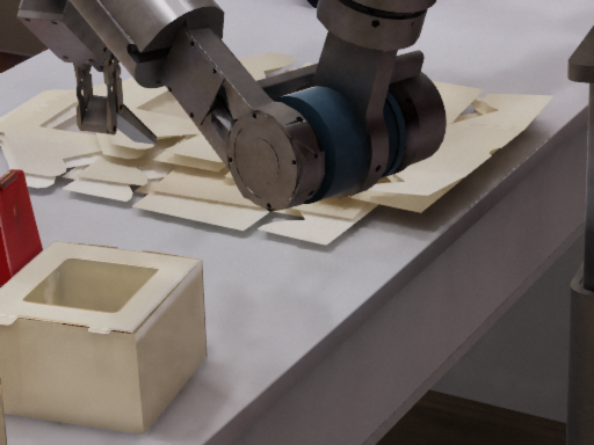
Query: How far does the cream box blank at pixel [477, 133] sit from point [57, 352]?
Result: approximately 60 cm
Query: Please report the distance between the lens and the cream box blank at pixel [477, 133].
Result: approximately 183 cm
Query: is point [372, 38] closer than 160 cm to the camera
Result: yes
Query: Along the camera's optical axis, how much farther is the loose box blank at pixel [225, 211] than point [215, 106]?
Result: approximately 55 cm
